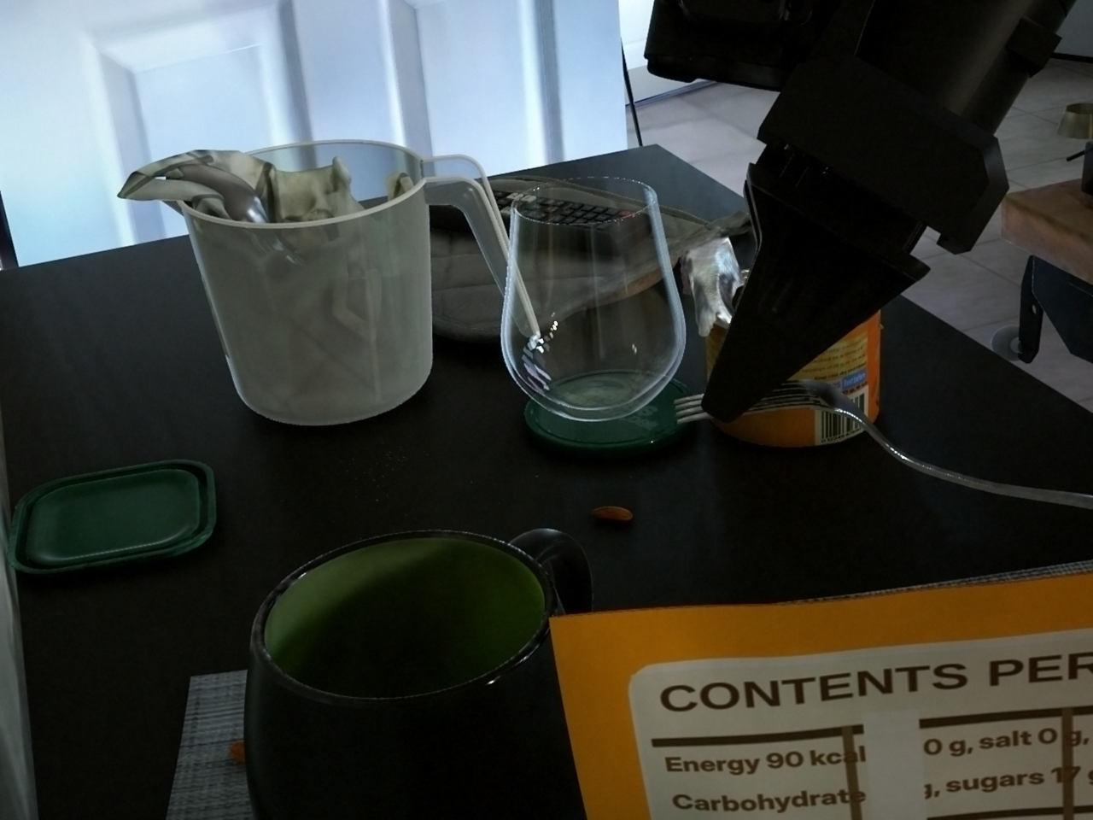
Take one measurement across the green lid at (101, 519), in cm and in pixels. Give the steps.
True span: about 9.5 cm
Edges: (9, 536), (215, 500)
Apparent span = sqrt((215 - 9)^2 + (536 - 500)^2) = 209 px
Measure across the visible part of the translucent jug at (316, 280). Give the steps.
True span: about 15.4 cm
Edges: (215, 323), (496, 206)
Apparent span = sqrt((496 - 215)^2 + (323 - 206)^2) = 304 px
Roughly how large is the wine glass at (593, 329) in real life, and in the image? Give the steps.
True span: about 12.2 cm
Edges: (593, 177), (593, 421)
Apparent span = 421 - 177 = 244 px
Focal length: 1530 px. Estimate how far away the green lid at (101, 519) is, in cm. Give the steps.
Depth = focal length * true span / apparent span = 1530 * 9.5 / 209 = 69.5 cm
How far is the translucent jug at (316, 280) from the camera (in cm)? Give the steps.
Depth = focal length * true span / apparent span = 1530 * 15.4 / 304 = 77.5 cm
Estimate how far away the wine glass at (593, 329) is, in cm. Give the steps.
Depth = focal length * true span / apparent span = 1530 * 12.2 / 244 = 76.5 cm
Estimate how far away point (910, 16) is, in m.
0.44
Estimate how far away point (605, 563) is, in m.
0.66
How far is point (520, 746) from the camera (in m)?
0.41
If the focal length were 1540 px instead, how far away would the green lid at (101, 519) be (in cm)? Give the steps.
Depth = focal length * true span / apparent span = 1540 * 9.5 / 209 = 70.0 cm
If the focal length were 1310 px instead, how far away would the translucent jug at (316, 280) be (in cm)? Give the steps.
Depth = focal length * true span / apparent span = 1310 * 15.4 / 304 = 66.4 cm
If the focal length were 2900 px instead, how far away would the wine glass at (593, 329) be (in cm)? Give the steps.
Depth = focal length * true span / apparent span = 2900 * 12.2 / 244 = 145.0 cm
